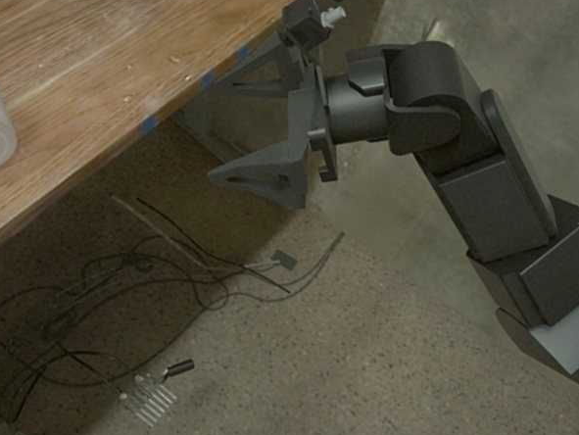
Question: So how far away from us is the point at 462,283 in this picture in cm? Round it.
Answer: 143 cm

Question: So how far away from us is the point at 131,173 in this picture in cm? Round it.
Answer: 160 cm

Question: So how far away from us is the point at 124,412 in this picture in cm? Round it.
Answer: 125 cm

